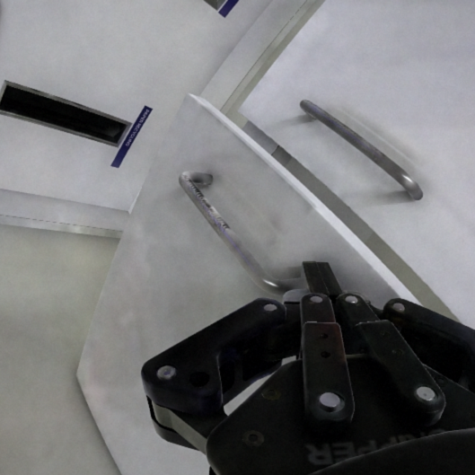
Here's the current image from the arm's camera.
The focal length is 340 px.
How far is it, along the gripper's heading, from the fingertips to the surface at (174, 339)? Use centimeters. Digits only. 6.5
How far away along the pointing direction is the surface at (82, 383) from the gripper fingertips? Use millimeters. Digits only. 177
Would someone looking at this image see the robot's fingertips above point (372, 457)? yes
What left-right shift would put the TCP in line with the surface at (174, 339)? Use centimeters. left: 9.6
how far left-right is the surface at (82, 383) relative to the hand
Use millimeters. left: 287
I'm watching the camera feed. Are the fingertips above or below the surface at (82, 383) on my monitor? above
